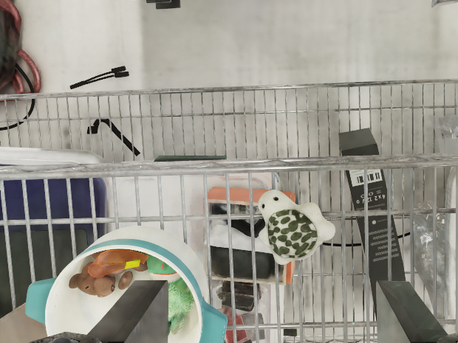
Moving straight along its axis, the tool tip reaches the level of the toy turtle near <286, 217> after 34 cm.
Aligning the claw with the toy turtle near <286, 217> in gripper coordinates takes 1 cm to the right and 4 cm down.
